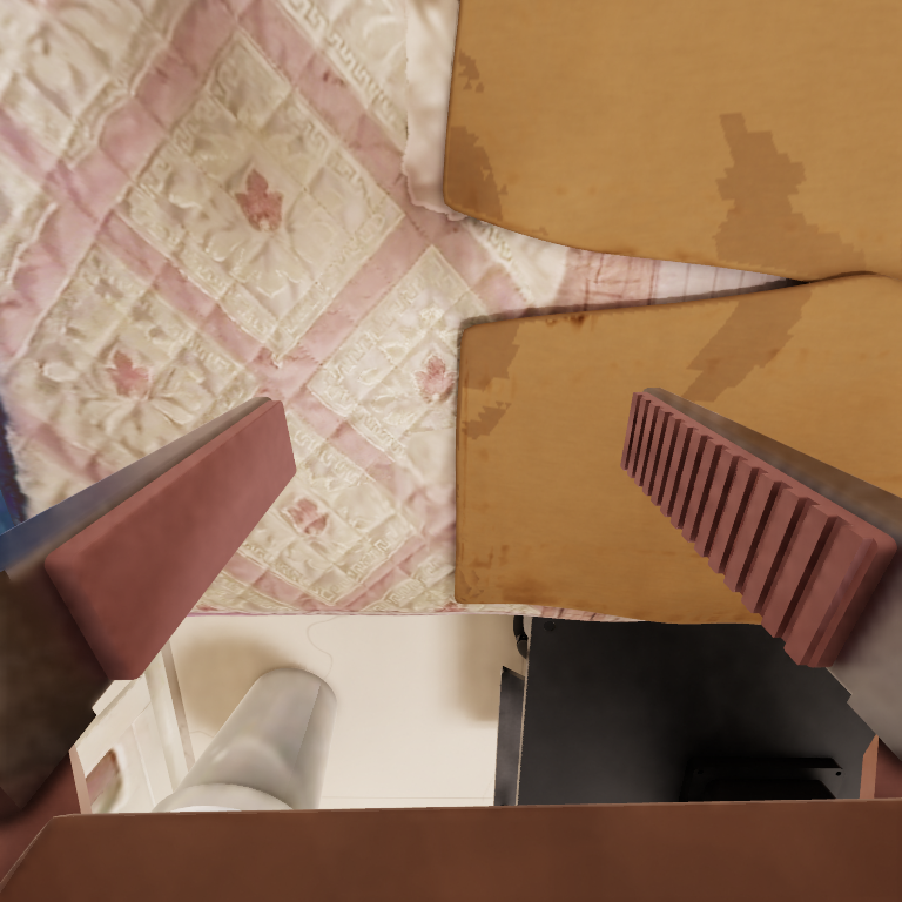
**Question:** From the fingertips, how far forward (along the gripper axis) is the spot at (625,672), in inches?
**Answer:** approximately 7 inches

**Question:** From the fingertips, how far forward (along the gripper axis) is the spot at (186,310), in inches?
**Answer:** approximately 5 inches

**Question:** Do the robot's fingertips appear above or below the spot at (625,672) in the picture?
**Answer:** above

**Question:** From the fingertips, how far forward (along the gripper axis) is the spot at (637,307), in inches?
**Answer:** approximately 4 inches

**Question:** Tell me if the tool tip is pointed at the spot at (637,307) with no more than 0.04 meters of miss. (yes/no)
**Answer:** no

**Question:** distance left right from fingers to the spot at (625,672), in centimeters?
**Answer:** right 19 centimeters

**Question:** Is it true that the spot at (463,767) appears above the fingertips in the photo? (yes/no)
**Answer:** no

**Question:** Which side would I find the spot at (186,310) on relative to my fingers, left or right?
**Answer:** left

